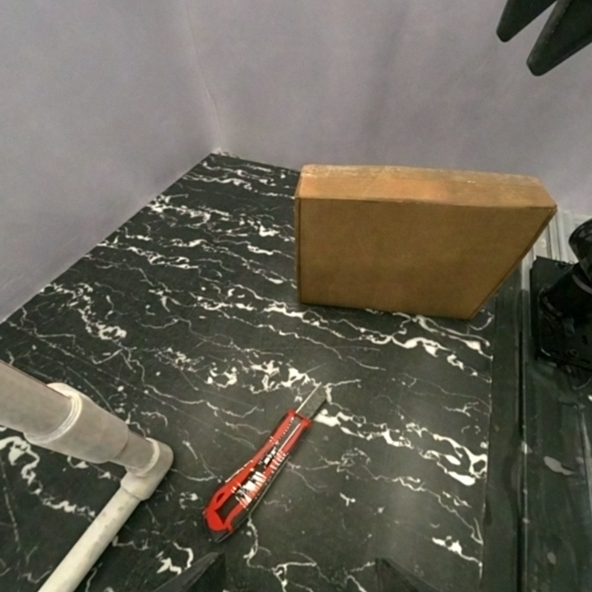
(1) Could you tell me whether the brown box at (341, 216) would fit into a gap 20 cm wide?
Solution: Nope.
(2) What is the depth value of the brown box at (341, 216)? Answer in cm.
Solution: Relative to the camera, the brown box at (341, 216) sits at a depth of 31.3 cm.
